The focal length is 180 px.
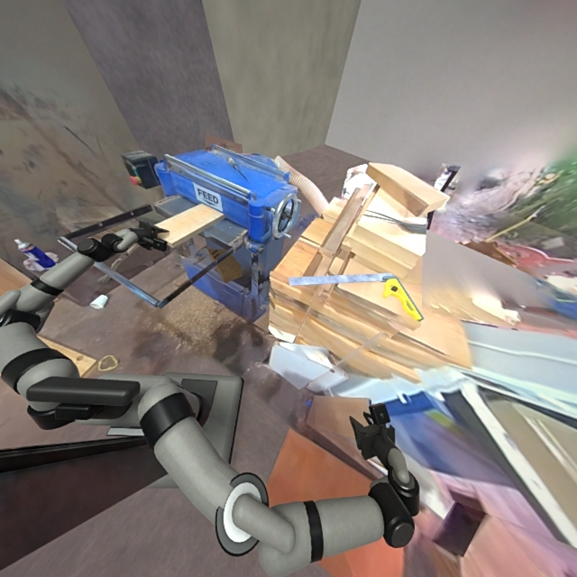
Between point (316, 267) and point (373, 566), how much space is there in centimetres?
146.5

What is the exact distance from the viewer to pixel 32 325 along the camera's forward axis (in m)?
0.504

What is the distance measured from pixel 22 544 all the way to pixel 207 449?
0.753 feet

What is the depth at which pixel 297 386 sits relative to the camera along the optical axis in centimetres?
122.8

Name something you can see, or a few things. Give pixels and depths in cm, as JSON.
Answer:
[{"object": "light wooden board", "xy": [202, 216], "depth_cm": 90.6}, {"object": "machine", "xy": [233, 231], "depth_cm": 91.9}]

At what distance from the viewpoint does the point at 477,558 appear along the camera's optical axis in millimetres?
794

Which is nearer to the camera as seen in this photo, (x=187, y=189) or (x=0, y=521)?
(x=0, y=521)

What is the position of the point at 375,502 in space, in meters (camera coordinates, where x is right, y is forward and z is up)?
(0.168, 0.339, -0.413)

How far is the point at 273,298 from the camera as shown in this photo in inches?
24.95

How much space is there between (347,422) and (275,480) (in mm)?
525

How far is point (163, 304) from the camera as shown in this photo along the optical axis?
636mm

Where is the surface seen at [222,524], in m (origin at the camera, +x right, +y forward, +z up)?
(-0.106, 0.281, -0.377)

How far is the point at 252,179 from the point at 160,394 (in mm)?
1015

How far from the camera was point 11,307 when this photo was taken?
0.486 meters

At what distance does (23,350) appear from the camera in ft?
1.371

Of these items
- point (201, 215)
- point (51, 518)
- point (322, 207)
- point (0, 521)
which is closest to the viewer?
point (0, 521)

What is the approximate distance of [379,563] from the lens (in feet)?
2.789

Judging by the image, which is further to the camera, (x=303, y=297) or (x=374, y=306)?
(x=303, y=297)
